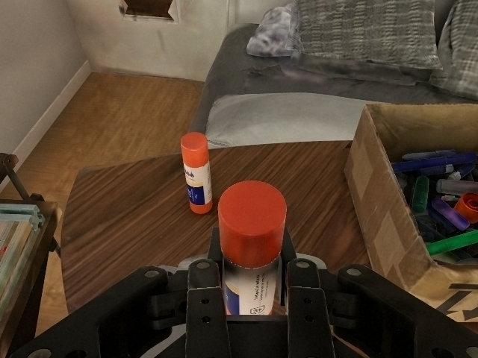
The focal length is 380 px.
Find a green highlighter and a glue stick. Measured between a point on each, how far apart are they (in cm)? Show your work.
Green highlighter: pixel (456, 244), depth ≈ 35.9 cm
Glue stick: pixel (197, 200), depth ≈ 41.9 cm
Offset in the image plane ≈ 25.8 cm
Depth offset = 41.9 - 35.9 = 6.0 cm
Total distance = sqrt(offset in the image plane^2 + depth offset^2) = sqrt(25.8^2 + 6.0^2) = 26.5 cm
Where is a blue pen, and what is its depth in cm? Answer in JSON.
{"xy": [463, 158], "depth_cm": 43.7}
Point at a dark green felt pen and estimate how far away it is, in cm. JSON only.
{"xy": [420, 206], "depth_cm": 38.7}
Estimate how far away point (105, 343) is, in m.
0.127
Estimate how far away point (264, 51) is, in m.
1.586
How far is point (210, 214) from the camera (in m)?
0.439
